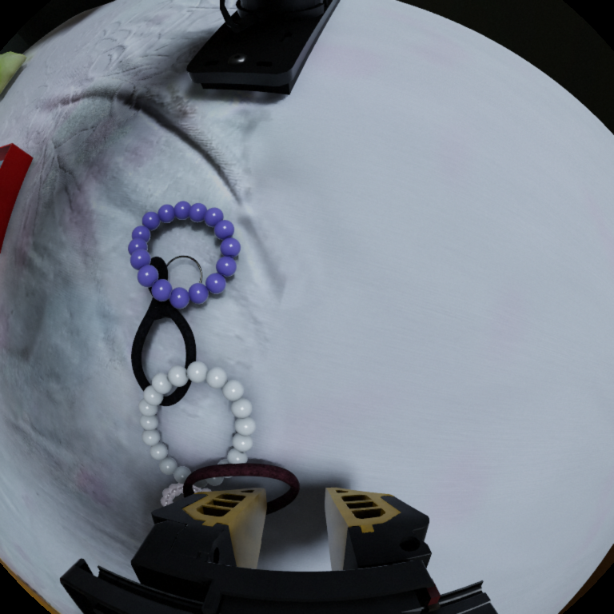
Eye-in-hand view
(1) Report the depth value at the black hair tie seen at 158,308. Answer in m. Answer in a sentence.
Solution: The camera's distance to the black hair tie seen at 158,308 comes out to 0.120 m.
(2) Report the depth value at the maroon hair band seen at 276,471. Answer in m. Answer in a sentence.
Solution: The camera's distance to the maroon hair band seen at 276,471 comes out to 0.113 m.
(3) Report the depth value at the white beaded bracelet seen at 153,393. Answer in m. Answer in a sentence.
Solution: The camera's distance to the white beaded bracelet seen at 153,393 comes out to 0.110 m.
(4) Report the depth value at the point at 254,0. Answer in m. Answer in a sentence.
Solution: The camera's distance to the point at 254,0 comes out to 0.099 m.
